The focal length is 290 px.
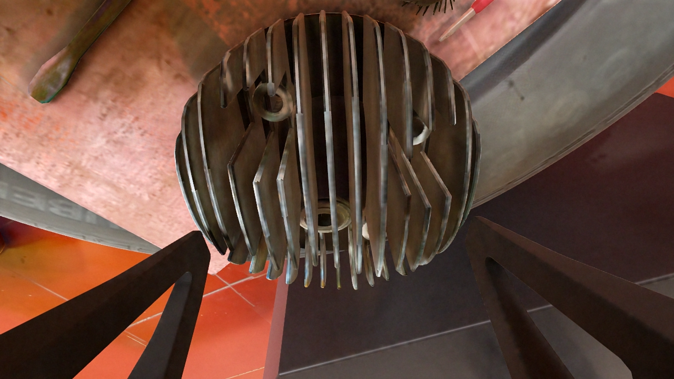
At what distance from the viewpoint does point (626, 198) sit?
261 mm

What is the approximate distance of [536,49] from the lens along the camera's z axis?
15.5 centimetres

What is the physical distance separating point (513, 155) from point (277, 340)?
294 millimetres

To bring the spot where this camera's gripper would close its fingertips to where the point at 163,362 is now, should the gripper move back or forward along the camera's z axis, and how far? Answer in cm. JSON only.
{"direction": "back", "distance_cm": 2.5}

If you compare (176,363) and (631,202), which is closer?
(176,363)

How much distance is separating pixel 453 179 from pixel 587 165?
11.22 inches

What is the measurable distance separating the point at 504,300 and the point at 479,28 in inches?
4.39

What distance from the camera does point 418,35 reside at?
0.419 ft

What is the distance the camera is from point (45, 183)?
164 mm

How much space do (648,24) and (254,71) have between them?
0.186 m

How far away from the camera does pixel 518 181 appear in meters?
0.194

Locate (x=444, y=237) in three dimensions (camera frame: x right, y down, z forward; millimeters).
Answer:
(50, 22, 134)

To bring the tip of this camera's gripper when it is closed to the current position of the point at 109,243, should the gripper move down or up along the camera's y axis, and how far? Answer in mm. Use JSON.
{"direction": "down", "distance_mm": 22}

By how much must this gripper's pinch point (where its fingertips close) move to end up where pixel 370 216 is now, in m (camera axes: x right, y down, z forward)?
(0.015, -0.005, 0.020)

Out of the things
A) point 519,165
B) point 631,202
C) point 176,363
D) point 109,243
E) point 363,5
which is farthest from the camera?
point 631,202

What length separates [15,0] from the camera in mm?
115

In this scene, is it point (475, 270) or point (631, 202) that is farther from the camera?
point (631, 202)

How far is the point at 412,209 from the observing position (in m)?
0.123

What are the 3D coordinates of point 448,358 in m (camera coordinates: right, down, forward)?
(0.101, 0.153, 0.264)

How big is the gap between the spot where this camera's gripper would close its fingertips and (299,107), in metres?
0.050

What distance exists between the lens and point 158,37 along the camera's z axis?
0.409 ft

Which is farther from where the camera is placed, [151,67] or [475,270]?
[151,67]

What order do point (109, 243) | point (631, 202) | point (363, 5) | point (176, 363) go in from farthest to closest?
point (631, 202), point (109, 243), point (363, 5), point (176, 363)

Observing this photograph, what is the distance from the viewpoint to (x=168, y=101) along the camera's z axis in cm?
14.0

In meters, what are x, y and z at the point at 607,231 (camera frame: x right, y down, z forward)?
(0.230, 0.036, 0.247)

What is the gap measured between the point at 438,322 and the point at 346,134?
20.0 cm

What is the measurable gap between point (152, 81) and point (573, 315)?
6.81 inches
